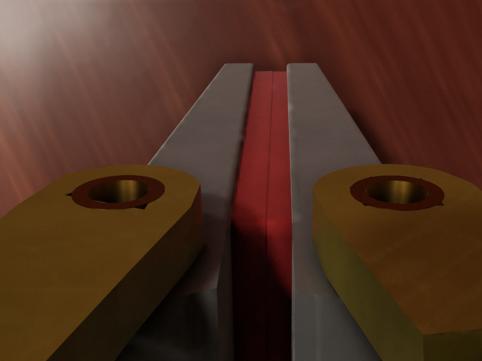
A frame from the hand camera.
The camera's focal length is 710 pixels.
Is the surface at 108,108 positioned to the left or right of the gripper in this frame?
Left
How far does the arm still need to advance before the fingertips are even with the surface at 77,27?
1.0 in
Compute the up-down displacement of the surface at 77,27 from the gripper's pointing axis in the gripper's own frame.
Up by 0.5 in
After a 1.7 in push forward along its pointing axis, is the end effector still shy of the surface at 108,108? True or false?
False
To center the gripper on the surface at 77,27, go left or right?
Left
